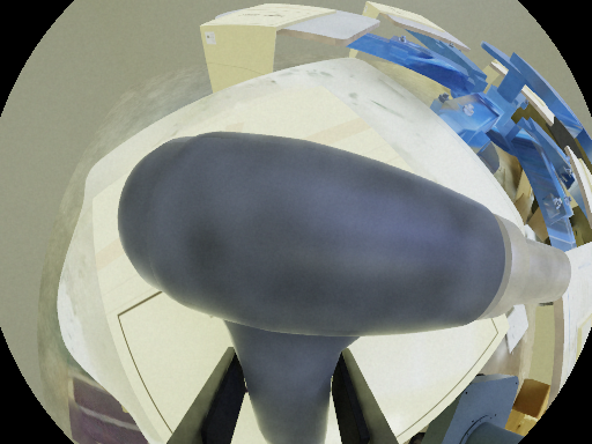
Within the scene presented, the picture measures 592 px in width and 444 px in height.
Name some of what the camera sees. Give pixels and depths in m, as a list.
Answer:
- hot air blower (371, 258): 0.041 m

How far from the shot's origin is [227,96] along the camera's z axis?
241 mm

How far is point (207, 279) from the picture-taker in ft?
0.147

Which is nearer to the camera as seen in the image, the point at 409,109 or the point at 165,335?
the point at 165,335

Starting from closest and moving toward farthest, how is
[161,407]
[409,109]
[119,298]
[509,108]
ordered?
[161,407] < [119,298] < [409,109] < [509,108]

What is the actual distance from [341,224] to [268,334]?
0.143 ft

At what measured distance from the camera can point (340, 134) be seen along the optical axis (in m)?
0.191

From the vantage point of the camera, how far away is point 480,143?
251 mm

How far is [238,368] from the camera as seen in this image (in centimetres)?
8.1

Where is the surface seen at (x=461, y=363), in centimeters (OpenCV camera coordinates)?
(12.9, 11.0, 10.7)

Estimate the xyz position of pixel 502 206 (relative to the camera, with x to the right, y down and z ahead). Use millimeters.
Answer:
(252, -19, 178)

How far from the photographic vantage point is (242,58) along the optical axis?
464 mm

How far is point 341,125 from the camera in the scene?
19.6 cm

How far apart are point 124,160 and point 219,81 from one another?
0.530 m

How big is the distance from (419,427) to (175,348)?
0.189 m

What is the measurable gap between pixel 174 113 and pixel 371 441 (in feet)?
1.115

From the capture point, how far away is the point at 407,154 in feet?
0.658
